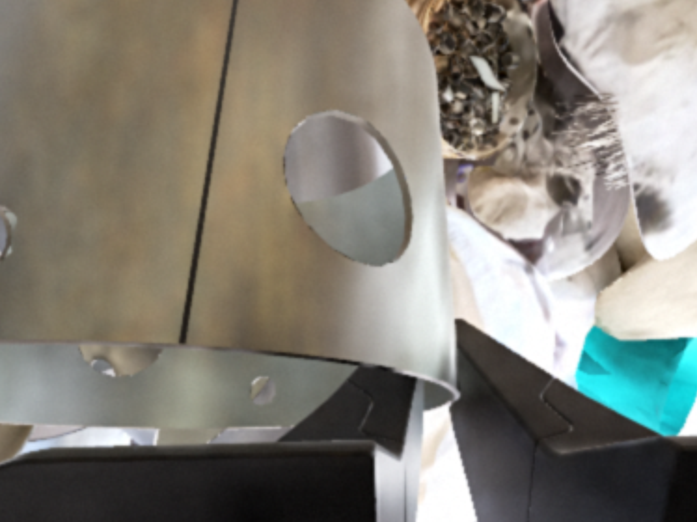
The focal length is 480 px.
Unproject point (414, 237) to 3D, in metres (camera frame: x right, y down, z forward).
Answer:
(0.010, -0.004, 0.073)

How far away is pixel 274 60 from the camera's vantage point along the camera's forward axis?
0.217 feet

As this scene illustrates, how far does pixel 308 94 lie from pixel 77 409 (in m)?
0.10

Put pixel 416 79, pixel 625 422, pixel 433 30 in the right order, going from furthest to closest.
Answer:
1. pixel 433 30
2. pixel 416 79
3. pixel 625 422

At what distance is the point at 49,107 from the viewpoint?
0.190 feet

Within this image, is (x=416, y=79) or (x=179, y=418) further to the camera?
(x=179, y=418)

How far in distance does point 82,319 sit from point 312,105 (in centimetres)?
3.8

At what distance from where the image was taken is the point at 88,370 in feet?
0.43

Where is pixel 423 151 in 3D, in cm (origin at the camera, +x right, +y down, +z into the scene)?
(1.3, -1.9, 8.4)

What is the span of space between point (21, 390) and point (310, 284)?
0.10 meters

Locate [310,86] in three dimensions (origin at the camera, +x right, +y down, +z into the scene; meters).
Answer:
(-0.005, -0.024, 0.068)

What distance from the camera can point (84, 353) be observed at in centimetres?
22.3

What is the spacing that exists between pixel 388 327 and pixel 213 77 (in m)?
0.04

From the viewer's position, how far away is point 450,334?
0.08 metres

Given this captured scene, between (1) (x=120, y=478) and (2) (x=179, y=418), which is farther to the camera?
(2) (x=179, y=418)

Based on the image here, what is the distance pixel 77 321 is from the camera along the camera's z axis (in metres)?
0.05

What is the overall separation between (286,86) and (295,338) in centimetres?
3.4

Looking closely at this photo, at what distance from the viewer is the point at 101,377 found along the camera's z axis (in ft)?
0.44

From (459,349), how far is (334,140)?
195mm

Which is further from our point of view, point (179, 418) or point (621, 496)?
point (179, 418)

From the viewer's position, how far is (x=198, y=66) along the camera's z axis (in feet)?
0.20

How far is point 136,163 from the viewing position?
0.06 m

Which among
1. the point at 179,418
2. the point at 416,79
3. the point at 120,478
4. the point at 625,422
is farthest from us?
the point at 179,418
